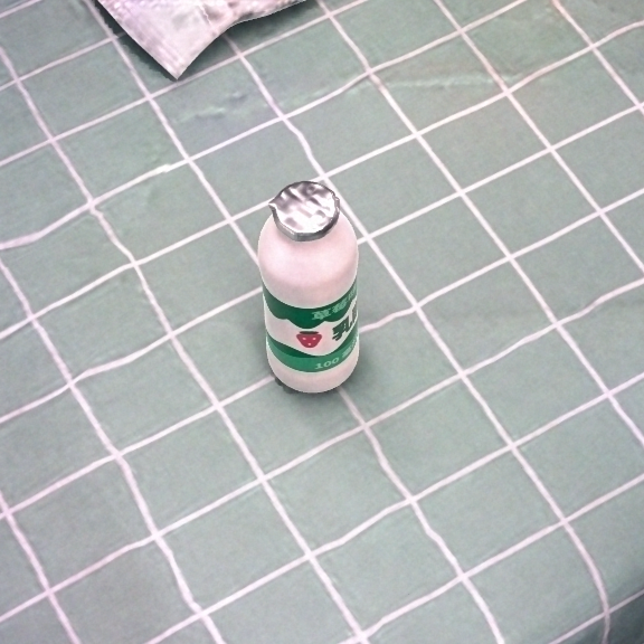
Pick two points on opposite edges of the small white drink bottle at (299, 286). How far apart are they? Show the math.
Real size ≈ 3.6 cm
Endpoints: (261, 286), (356, 286)
Apparent size = 356 - 261 = 95 px
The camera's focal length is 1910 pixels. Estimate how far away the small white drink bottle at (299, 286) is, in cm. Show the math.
Distance = focal length × real size / apparent size = 1910 × 3.6 / 95 = 72.4 cm
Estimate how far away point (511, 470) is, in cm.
77.0
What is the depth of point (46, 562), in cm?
74.4
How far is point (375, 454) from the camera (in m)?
0.77
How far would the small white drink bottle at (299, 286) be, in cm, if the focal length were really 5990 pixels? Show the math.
Distance = focal length × real size / apparent size = 5990 × 3.6 / 95 = 227.0 cm
